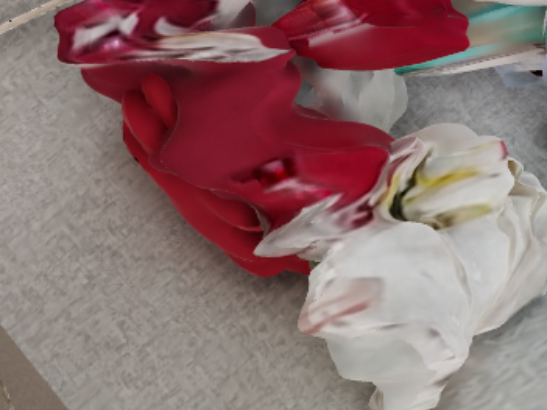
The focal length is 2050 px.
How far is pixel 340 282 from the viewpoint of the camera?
75.4 cm

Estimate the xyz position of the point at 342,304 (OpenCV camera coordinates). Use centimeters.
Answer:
(2.5, 3.7, 75.2)

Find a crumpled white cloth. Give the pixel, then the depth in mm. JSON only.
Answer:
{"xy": [402, 312], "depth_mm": 748}

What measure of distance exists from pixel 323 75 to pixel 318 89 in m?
0.01

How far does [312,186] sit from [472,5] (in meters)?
0.10

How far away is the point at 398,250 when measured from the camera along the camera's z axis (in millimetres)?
758

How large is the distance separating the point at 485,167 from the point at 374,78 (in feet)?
0.20

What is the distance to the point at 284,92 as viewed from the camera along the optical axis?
773 millimetres

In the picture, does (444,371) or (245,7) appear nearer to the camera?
(444,371)

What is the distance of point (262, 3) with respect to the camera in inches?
32.05

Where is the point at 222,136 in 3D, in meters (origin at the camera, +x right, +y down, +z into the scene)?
(-0.019, -0.026, 0.777)

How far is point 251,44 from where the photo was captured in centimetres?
78.0

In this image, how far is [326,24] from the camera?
771 mm

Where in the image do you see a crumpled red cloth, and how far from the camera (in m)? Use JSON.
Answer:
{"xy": [198, 36], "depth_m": 0.790}

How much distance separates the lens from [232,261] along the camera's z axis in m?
0.83

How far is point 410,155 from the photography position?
774 mm

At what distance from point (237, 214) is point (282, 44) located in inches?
2.71
